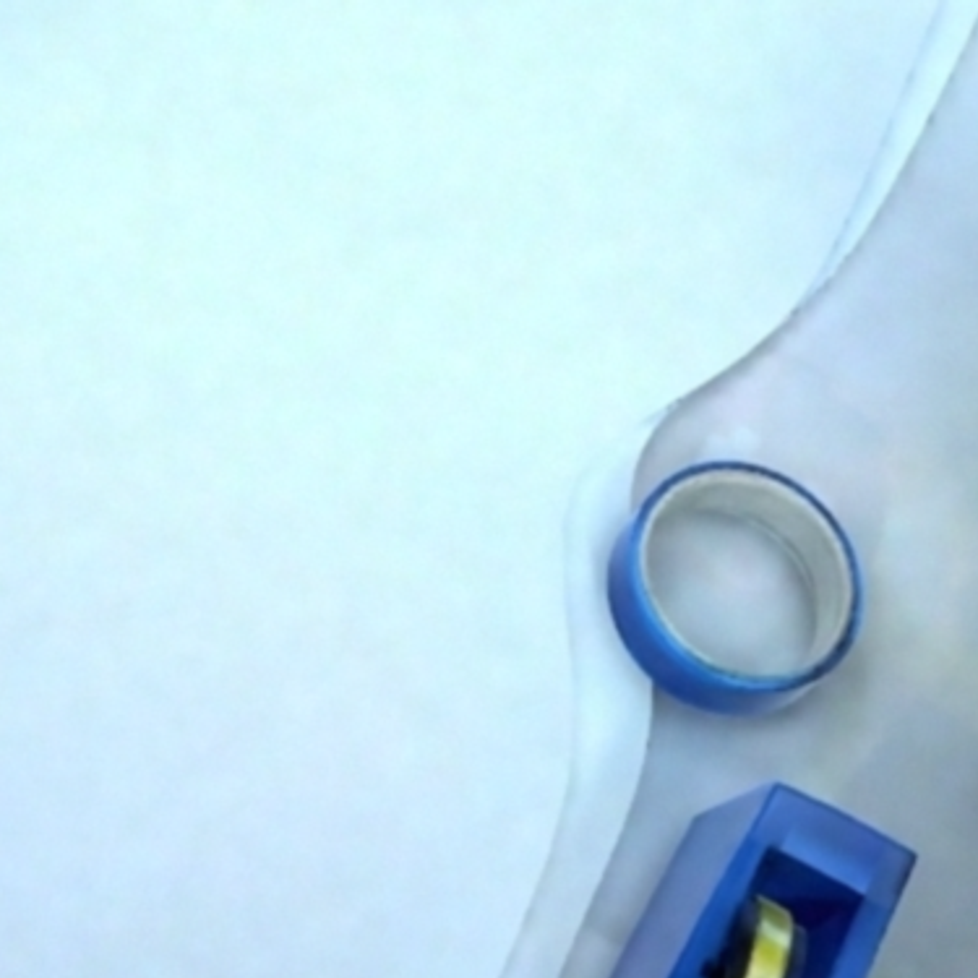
| the blue tape roll near [629, 590] observed depth | 43 inches. |
| width (the blue tape roll near [629, 590]) | 4 inches. |
